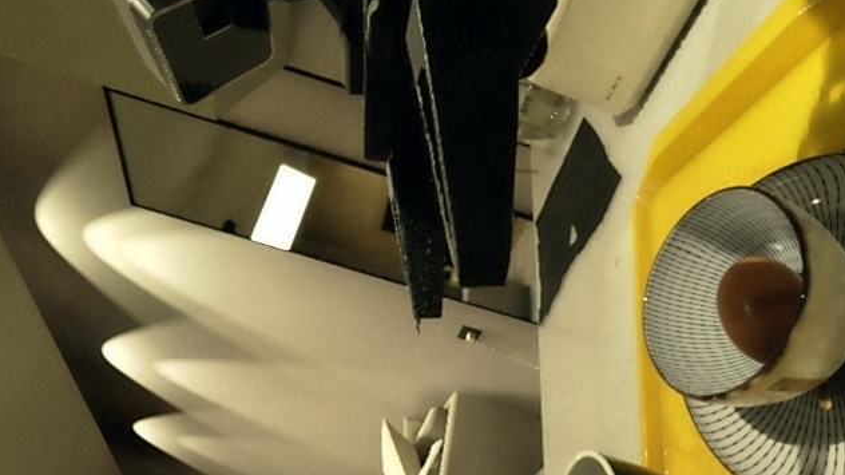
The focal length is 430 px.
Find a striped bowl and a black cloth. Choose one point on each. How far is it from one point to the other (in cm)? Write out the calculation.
Striped bowl: pixel (689, 368), depth ≈ 25.3 cm
Black cloth: pixel (579, 208), depth ≈ 69.4 cm
Difference across the image ≈ 12.0 cm
Depth difference = 69.4 − 25.3 = 44.1 cm
Distance = √(difference across the image² + depth difference²) = √(12.0² + 44.1²) = 45.7 cm
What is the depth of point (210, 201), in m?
1.589
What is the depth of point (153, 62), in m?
0.146
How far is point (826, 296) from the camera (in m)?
0.177
